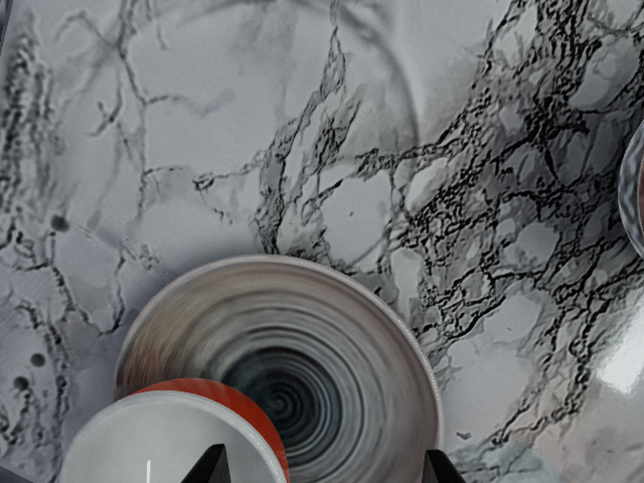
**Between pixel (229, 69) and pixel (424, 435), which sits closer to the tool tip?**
Pixel (424, 435)

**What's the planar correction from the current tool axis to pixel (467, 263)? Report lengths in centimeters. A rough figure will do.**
Right by 8 cm, then down by 3 cm

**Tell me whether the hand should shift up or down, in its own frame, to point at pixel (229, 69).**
Up

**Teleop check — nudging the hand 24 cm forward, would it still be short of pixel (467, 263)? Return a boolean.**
False

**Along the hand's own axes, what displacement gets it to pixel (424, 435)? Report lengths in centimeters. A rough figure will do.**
Right by 5 cm, then down by 11 cm, then forward by 10 cm

